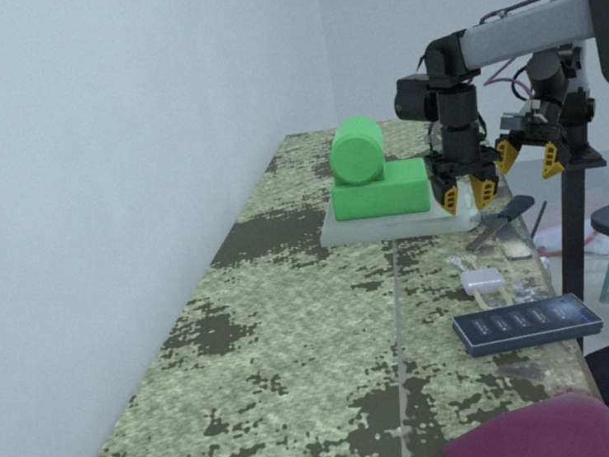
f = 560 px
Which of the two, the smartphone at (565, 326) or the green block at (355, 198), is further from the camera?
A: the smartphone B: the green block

B

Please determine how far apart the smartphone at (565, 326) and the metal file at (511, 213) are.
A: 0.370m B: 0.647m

A

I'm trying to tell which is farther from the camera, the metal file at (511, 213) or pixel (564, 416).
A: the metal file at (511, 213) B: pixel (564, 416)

A

